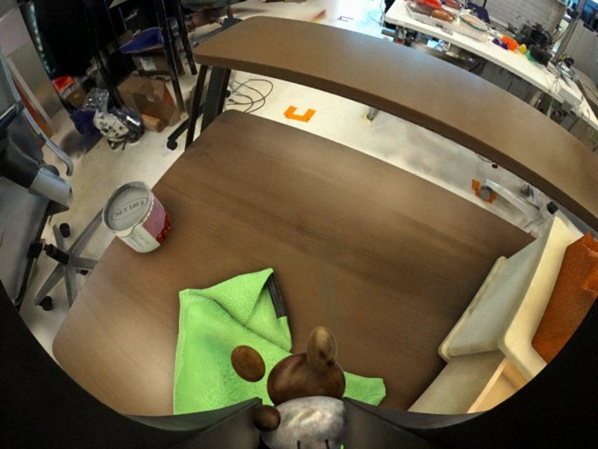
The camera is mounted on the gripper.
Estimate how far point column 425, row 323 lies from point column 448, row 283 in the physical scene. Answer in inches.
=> 2.2
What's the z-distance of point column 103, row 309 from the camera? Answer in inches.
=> 9.9
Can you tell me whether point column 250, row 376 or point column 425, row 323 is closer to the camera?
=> point column 250, row 376
